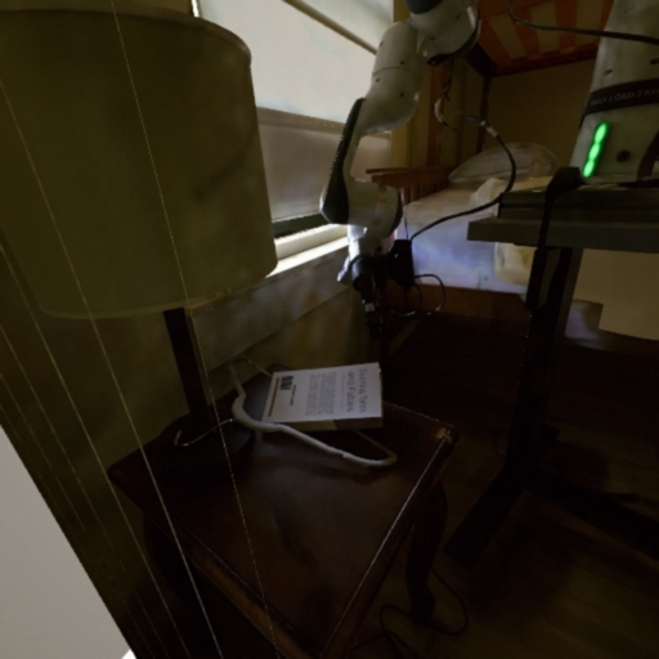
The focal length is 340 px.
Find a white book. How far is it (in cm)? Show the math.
Pixel: (353, 391)
Edge pixels: (266, 401), (382, 395)
Span in the image = √((382 - 266)² + (401 - 395)²) = 116 px
True span ≈ 19.8 cm
Distance = focal length · true span / span in the image = 340 · 19.8 / 116 = 58.0 cm
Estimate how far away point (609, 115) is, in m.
0.540
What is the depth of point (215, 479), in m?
0.472
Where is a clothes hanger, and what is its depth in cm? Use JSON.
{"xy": [242, 417], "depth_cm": 54.3}
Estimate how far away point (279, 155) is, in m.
0.808
